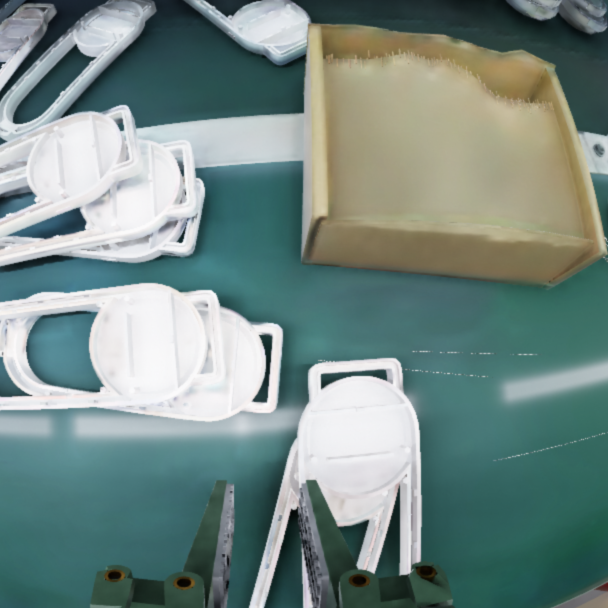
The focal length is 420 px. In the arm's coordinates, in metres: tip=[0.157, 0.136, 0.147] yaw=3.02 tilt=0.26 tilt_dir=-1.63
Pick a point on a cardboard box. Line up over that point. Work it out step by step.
Cardboard box: pixel (407, 134)
Where the gripper would land: (265, 482)
Error right in the image ≈ 0.079 m
Error up in the image ≈ 0.188 m
Image right, in the arm's axes = (cos(yaw), sin(yaw)) = (cos(3.02), sin(3.02)) = (-0.993, 0.121)
Image up, in the arm's axes = (-sin(yaw), cos(yaw)) = (-0.121, -0.993)
Move = error right * image right + error up * image up = 0.079 * (-0.993, 0.121) + 0.188 * (-0.121, -0.993) = (-0.101, -0.177) m
Target = tip + move = (0.157, 0.136) + (-0.101, -0.177) = (0.056, -0.041) m
Distance to move = sqrt((-0.101)^2 + (-0.177)^2) = 0.204 m
Lined up to begin with (within 0.02 m)? 0.204 >= 0.02, so no
